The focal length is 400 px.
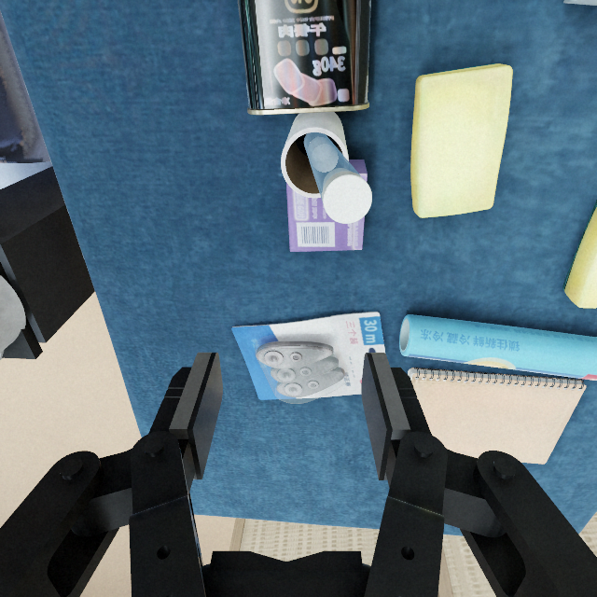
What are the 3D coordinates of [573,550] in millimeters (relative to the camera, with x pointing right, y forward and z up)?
(56, 81, -52)

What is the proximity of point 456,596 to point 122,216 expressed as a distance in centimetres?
99.3

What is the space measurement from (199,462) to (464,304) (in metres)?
0.382

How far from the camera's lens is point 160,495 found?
3.60 inches

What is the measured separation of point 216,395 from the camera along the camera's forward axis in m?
0.141

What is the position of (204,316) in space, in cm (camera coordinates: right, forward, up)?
(-11.1, 46.9, -2.2)

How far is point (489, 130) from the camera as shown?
30.7 cm

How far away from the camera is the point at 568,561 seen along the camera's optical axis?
7.9 cm

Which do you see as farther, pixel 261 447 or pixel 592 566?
pixel 261 447

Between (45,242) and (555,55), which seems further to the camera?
(45,242)

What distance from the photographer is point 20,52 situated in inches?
13.08

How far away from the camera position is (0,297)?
1.462 ft

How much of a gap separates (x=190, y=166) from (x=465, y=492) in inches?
13.97

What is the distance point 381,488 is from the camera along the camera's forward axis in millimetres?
630

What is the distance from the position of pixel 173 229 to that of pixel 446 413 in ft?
1.319

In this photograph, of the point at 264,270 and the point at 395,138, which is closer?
the point at 395,138

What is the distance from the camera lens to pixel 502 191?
0.365 metres

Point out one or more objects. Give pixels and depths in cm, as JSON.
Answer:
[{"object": "clear tube", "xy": [324, 164], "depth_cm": 19.9}, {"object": "yellow sponge", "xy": [466, 163], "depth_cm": 32.1}, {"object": "blue cylinder", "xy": [522, 357], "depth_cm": 41.2}]
